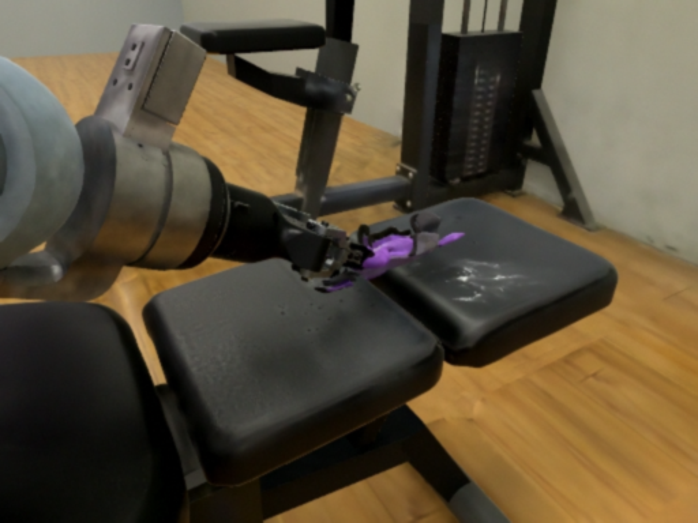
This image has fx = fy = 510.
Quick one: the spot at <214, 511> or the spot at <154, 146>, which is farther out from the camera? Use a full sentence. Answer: Between the spot at <214, 511> and the spot at <154, 146>, the one that lies farther from the camera is the spot at <214, 511>.
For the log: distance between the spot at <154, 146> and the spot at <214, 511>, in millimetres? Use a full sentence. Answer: Measured in 3D, the distance from the spot at <154, 146> to the spot at <214, 511> is 321 mm.
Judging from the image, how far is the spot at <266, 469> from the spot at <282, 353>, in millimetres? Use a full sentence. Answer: The actual distance between the spot at <266, 469> and the spot at <282, 353> is close to 93 mm.
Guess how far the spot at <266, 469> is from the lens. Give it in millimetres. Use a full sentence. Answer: The spot at <266, 469> lies at roughly 375 mm from the camera.
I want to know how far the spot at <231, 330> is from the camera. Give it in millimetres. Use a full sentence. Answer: In this image, the depth of the spot at <231, 330> is roughly 459 mm.
